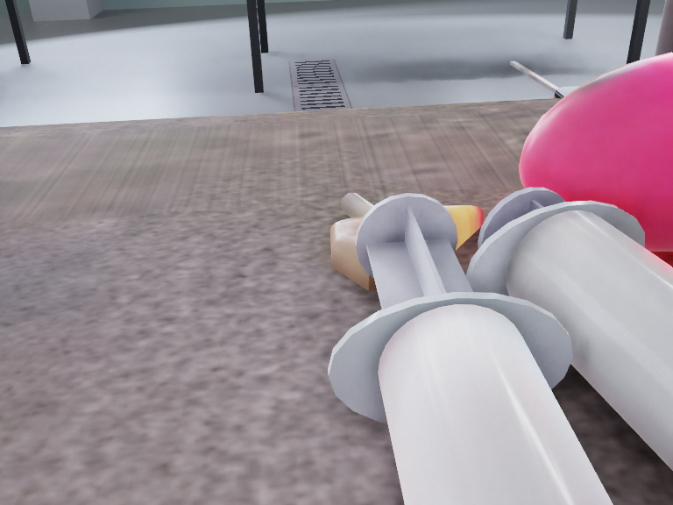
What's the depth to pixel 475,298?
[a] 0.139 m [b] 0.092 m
a
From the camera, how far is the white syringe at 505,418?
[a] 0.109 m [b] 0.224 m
a
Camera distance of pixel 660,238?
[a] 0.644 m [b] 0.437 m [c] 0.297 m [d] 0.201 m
d
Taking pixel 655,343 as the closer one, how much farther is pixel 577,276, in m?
0.023 m
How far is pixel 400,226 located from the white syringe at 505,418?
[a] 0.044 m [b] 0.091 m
b
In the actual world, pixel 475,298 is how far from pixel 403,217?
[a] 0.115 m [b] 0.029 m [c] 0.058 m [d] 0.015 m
c
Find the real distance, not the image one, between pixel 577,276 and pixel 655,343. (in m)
0.027 m
